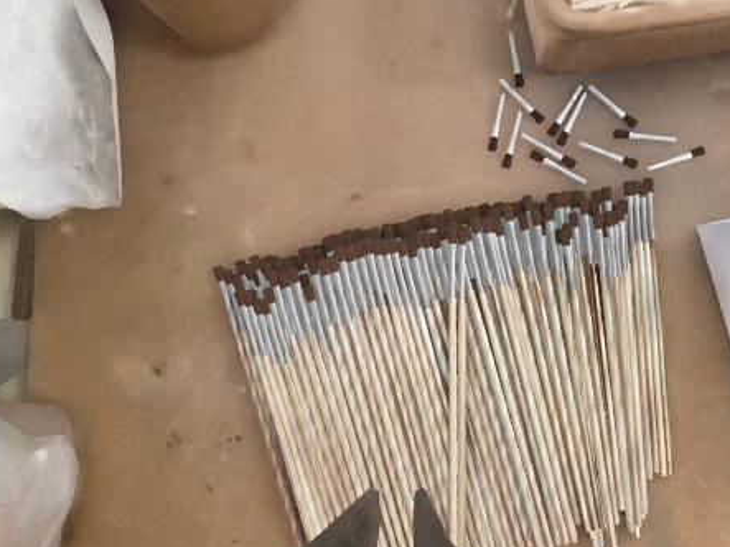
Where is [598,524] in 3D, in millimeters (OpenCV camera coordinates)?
(132, 139, 212)

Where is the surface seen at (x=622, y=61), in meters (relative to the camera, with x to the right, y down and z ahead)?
(0.174, -0.142, 0.237)

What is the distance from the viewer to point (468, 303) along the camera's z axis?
23.6 cm

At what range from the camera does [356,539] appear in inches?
3.21

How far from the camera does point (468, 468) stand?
22.3 cm

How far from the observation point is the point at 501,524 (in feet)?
0.713

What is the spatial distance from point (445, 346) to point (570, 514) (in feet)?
0.367

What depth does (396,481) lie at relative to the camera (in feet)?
0.755

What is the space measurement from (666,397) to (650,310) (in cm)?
5.3

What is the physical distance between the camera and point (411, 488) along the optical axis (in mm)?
229

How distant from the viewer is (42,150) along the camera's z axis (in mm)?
201

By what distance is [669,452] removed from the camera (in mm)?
220

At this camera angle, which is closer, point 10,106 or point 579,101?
point 10,106

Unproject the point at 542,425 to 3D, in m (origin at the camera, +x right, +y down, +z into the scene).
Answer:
(0.101, 0.085, 0.215)

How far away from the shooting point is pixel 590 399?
216 mm

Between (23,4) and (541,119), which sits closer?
(23,4)

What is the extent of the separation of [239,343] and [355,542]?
20.3 cm

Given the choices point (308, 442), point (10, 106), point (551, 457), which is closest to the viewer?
point (10, 106)

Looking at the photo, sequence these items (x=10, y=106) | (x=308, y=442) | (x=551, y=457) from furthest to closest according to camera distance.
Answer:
(x=308, y=442), (x=551, y=457), (x=10, y=106)

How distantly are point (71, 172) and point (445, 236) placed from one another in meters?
0.190

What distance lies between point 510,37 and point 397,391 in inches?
9.66

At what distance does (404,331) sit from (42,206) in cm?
20.1
